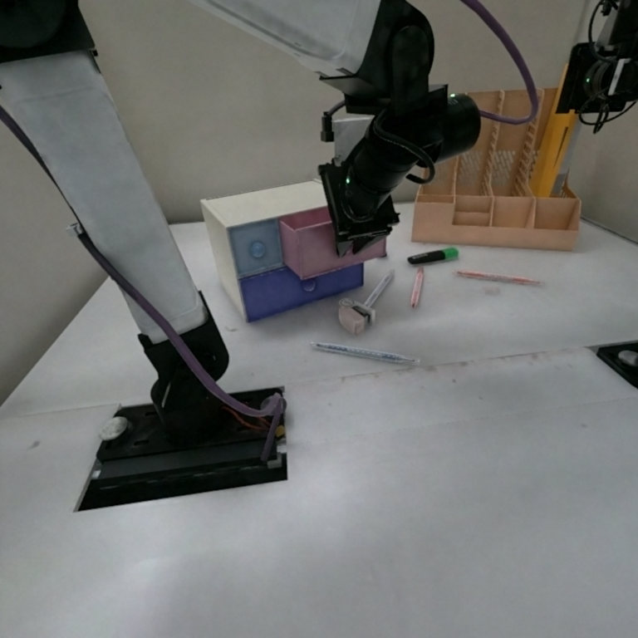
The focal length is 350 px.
what is the distance from camera to the light brown desk organizer seen at [446, 211] minus the distance to the point at [366, 298]
Options: 13cm | 24cm
13cm
Depth to the point at [630, 462], please.
Options: 58cm | 33cm
33cm
what depth is the white drawer box seen at [301, 266] at
Options: 11cm | 50cm | 107cm | 23cm
50cm
Please identify which of the point at [627, 514] and the point at [296, 32] is nearest the camera.
Options: the point at [627, 514] | the point at [296, 32]
the point at [296, 32]
Estimate the camera's range to the point at [362, 50].
Options: 16cm | 26cm
26cm
Does the point at [553, 185] or the point at [182, 288] sit farther from the camera?
Options: the point at [553, 185] | the point at [182, 288]
the point at [553, 185]
Estimate the true distance between the point at [627, 514] and the light brown desk organizer seen at [446, 211].
Options: 60cm | 113cm | 32cm
60cm
